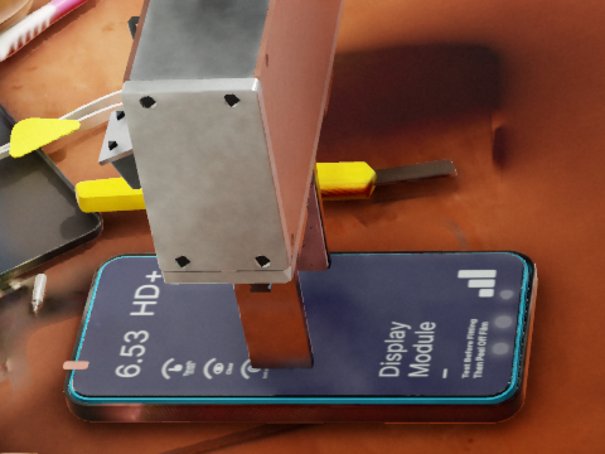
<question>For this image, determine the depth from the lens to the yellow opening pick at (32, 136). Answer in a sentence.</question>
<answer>In camera coordinates, the yellow opening pick at (32, 136) has a depth of 1.169 metres.</answer>
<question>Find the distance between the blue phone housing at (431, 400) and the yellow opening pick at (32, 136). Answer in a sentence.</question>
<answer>A string stretched from the blue phone housing at (431, 400) to the yellow opening pick at (32, 136) would measure 0.231 metres.</answer>
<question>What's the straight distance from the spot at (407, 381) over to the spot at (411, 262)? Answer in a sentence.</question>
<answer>distance from the spot at (407, 381) to the spot at (411, 262) is roughly 0.062 metres</answer>
